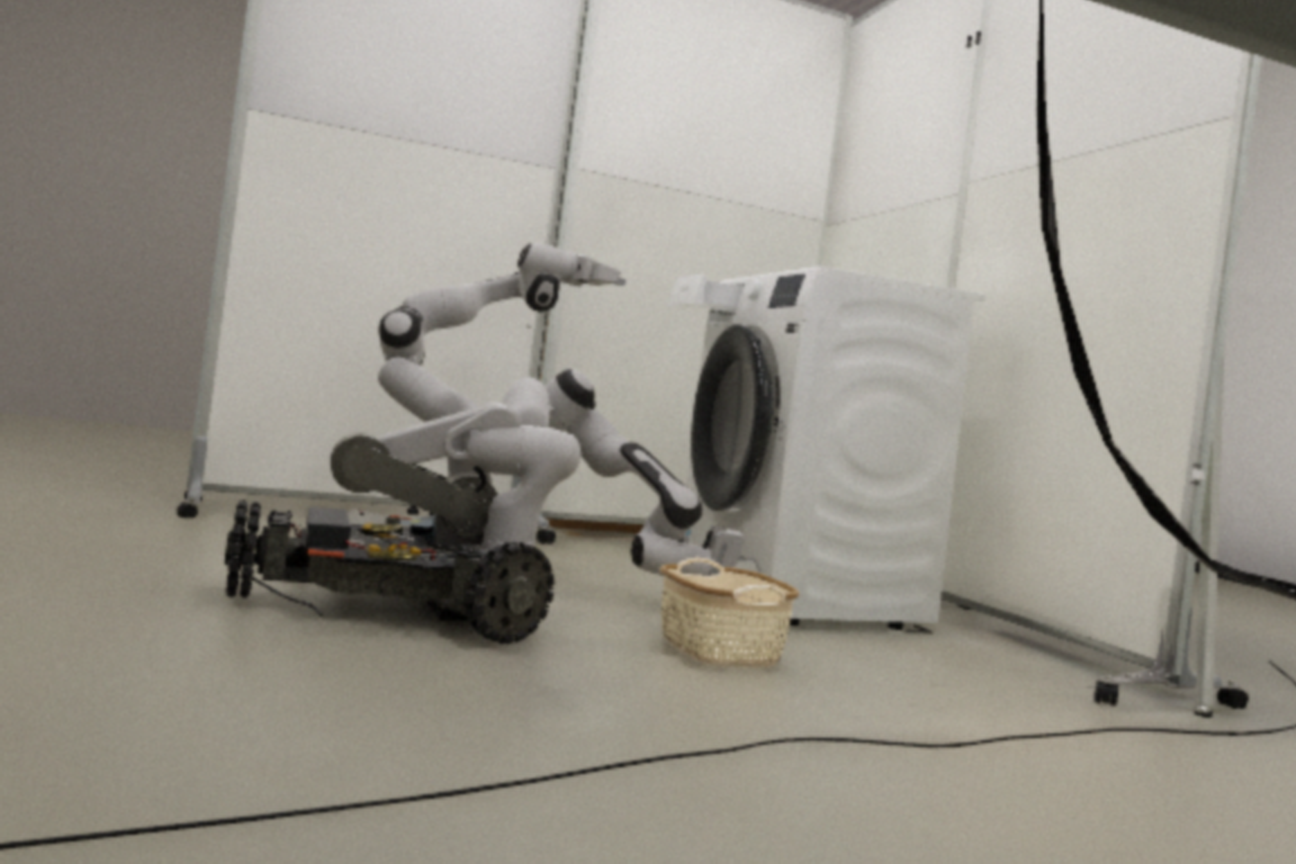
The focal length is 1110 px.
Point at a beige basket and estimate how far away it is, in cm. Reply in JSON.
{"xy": [691, 606], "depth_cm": 217.5}
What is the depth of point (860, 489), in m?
2.696
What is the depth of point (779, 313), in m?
2.729
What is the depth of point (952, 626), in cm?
292.9
